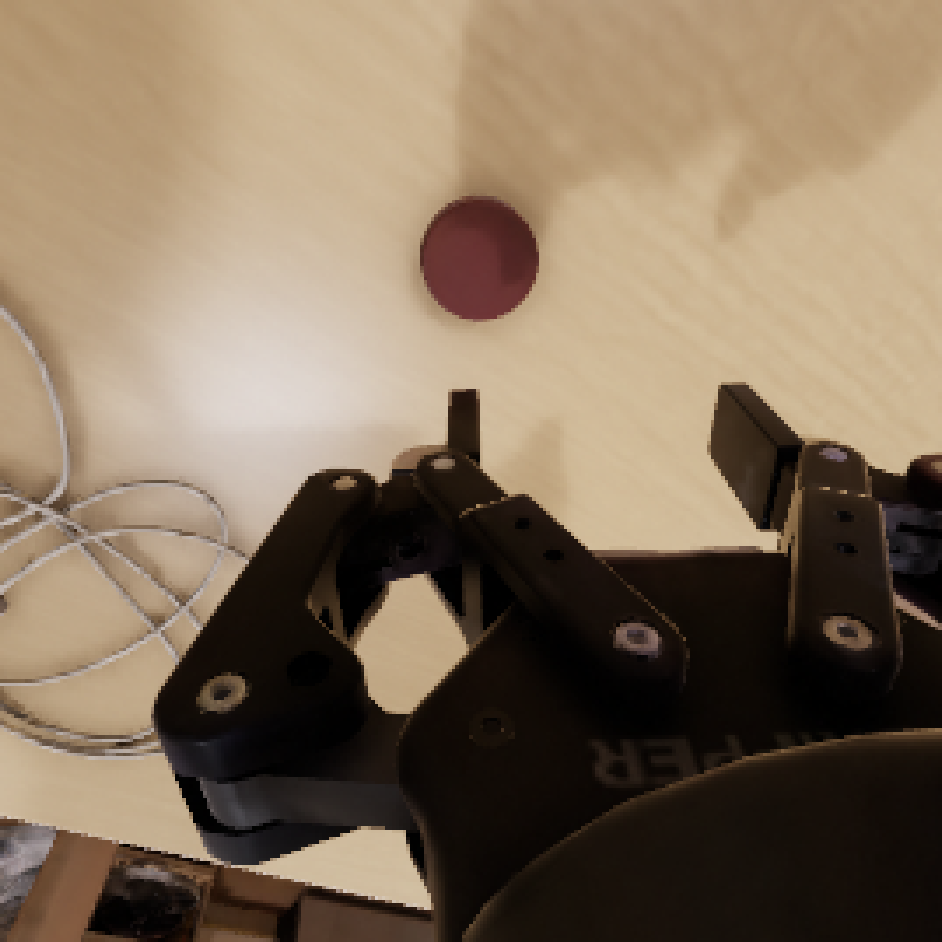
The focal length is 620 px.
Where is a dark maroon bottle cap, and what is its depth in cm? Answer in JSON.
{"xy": [485, 271], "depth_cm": 21.0}
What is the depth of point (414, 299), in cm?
22.4
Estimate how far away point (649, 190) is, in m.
0.215
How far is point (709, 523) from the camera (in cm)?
29.0
